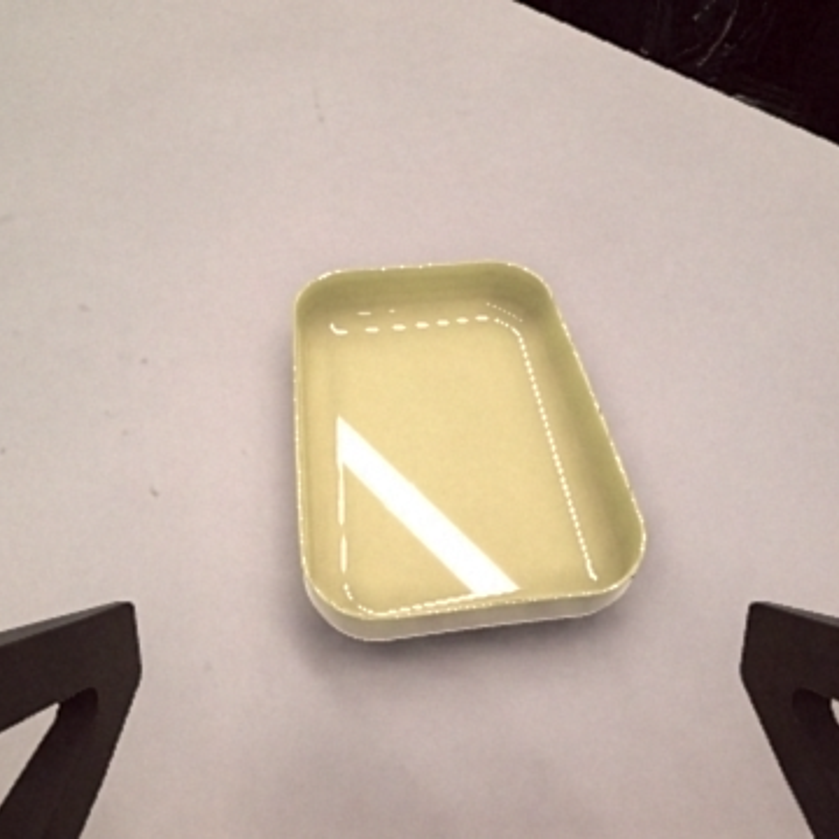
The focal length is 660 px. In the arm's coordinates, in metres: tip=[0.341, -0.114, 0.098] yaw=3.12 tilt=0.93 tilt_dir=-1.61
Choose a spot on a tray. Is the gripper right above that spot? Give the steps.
Tray: at (509, 520)
Going straight down, the gripper lands at: (427, 724)
Offset right in the picture: about 0.023 m
Offset up in the picture: about 0.053 m
Picture right, in the arm's axes = (cos(yaw), sin(yaw)) = (cos(3.12), sin(3.12)) = (-1.000, 0.022)
Picture up, in the arm's axes = (-sin(yaw), cos(yaw)) = (-0.022, -1.000)
Move = offset right * picture right + offset up * picture up = 0.023 * (-1.000, 0.022) + 0.053 * (-0.022, -1.000) = (-0.024, -0.052) m
New position = tip + move = (0.341, -0.114) + (-0.024, -0.052) = (0.317, -0.166) m
Length of the move = sqrt((-0.024)^2 + (-0.052)^2) = 0.057 m
Lined up (within 0.02 m)? 0.057 >= 0.02, so no
